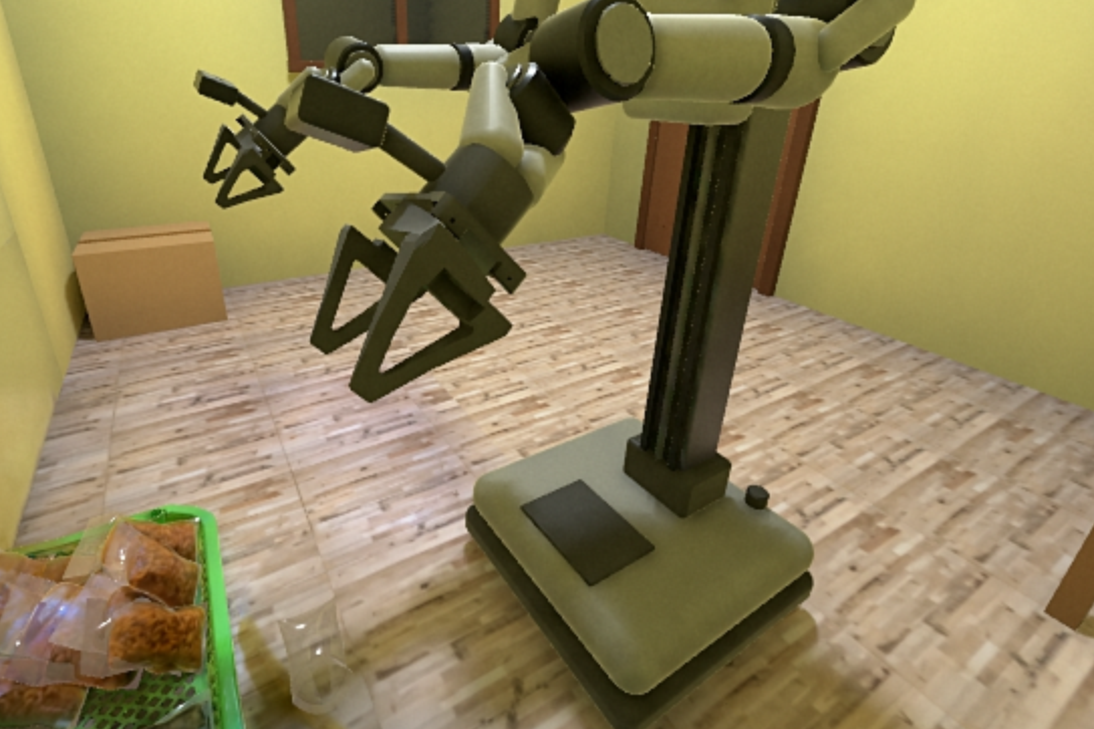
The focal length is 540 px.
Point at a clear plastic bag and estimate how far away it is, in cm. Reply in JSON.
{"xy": [321, 643], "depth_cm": 91.0}
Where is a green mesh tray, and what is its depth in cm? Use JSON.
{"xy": [208, 589], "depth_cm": 97.6}
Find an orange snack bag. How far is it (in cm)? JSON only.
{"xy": [170, 629], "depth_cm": 87.5}
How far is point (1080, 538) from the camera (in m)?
1.217
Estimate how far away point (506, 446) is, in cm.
148.4
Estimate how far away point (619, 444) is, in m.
1.193
